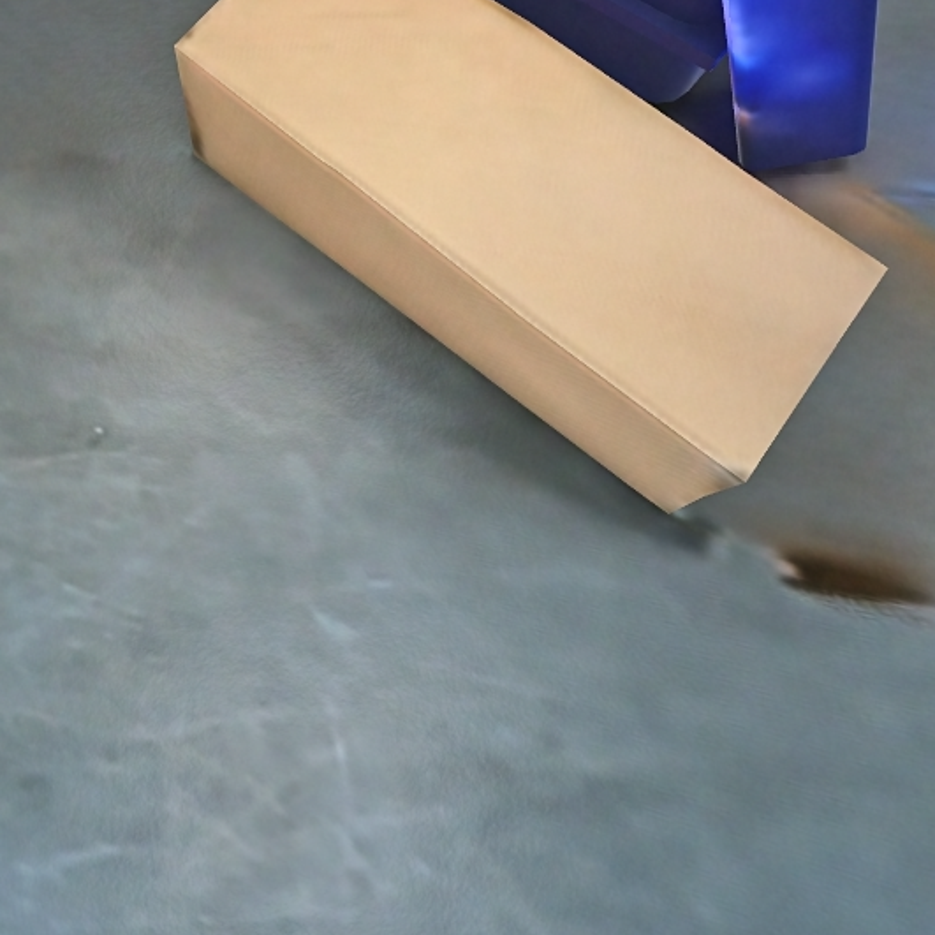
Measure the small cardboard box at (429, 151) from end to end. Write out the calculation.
Physical size: about 21.4 cm
Edge pixels: (215, 4), (797, 404)
Size in pixels = sqrt((797 - 215)^2 + (404 - 4)^2) = 706 px
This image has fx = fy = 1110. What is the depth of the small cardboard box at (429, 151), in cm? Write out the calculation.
Distance from the camera = focal length * physical size / size in pixels = 1110 * 21.4 / 706 = 33.6 cm
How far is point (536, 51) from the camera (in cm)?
34.3
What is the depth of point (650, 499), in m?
0.378
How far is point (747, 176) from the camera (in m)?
0.331
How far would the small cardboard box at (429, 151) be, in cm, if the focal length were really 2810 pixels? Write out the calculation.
Distance from the camera = focal length * physical size / size in pixels = 2810 * 21.4 / 706 = 85.2 cm
